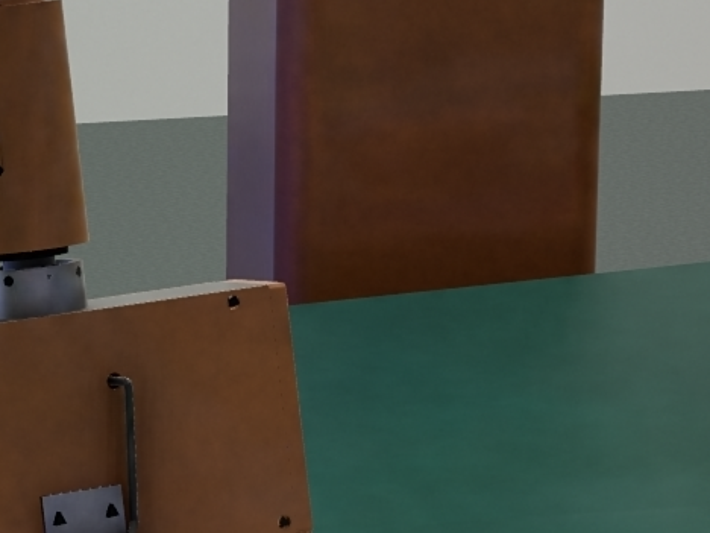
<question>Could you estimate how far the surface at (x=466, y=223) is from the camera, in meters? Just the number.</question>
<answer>2.55</answer>
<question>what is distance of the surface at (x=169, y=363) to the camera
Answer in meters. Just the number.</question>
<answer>1.93</answer>
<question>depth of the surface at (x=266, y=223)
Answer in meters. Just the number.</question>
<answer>2.56</answer>
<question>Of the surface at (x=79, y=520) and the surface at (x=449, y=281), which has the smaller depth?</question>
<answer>surface at (x=79, y=520)</answer>
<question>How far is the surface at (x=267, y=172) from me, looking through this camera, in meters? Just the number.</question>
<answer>2.55</answer>
